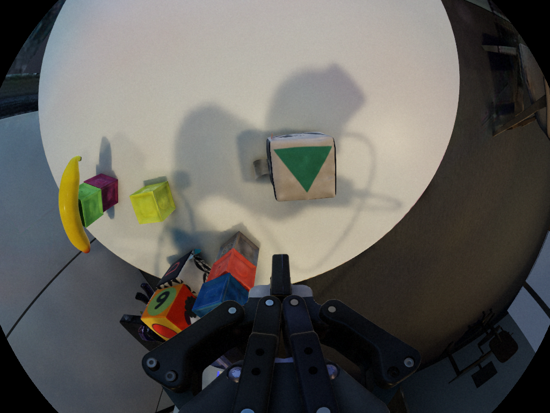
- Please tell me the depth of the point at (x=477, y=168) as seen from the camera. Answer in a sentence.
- The point at (x=477, y=168) has a depth from the camera of 39.7 in.
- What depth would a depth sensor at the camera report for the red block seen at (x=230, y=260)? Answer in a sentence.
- The camera sees the red block seen at (x=230, y=260) at a depth of 11.4 in.
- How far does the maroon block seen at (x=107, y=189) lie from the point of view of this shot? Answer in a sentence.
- The maroon block seen at (x=107, y=189) has a depth from the camera of 11.9 in.
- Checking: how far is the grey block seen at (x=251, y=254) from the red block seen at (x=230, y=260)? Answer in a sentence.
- The direct distance between the grey block seen at (x=251, y=254) and the red block seen at (x=230, y=260) works out to 2.6 in.
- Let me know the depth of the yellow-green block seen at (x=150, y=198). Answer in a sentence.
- Relative to the camera, the yellow-green block seen at (x=150, y=198) sits at a depth of 11.4 in.
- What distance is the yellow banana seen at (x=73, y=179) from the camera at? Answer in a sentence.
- The distance from the camera to the yellow banana seen at (x=73, y=179) is 8.0 in.
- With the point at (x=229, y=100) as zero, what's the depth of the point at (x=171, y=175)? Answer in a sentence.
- The depth of the point at (x=171, y=175) minus the depth of the point at (x=229, y=100) comes out to 1.9 in.
